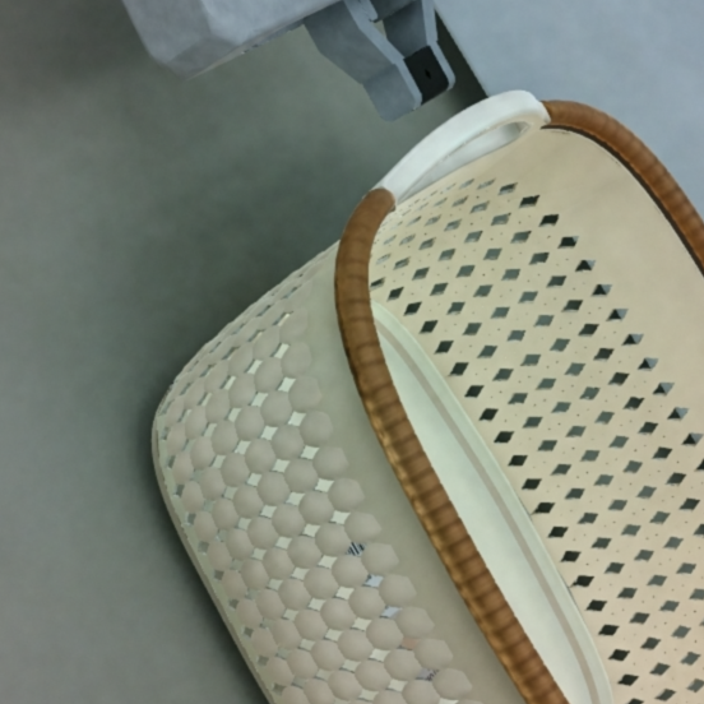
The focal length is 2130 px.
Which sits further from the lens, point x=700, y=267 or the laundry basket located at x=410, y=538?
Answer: point x=700, y=267
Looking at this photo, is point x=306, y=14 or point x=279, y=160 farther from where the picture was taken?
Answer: point x=279, y=160
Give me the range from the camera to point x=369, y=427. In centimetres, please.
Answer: ~72.2cm
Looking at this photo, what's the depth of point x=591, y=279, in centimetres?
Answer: ~90.4cm
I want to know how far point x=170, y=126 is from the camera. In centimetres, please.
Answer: ~91.1cm
